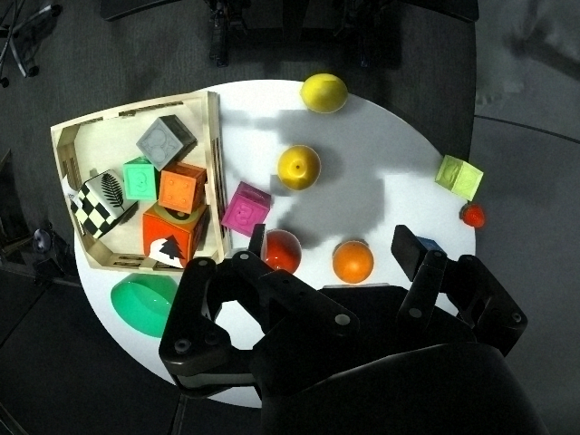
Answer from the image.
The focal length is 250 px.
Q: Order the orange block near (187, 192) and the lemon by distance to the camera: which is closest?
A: lemon
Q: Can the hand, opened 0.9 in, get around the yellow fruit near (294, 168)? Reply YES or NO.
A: NO.
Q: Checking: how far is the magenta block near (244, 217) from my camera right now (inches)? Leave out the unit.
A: 13.7
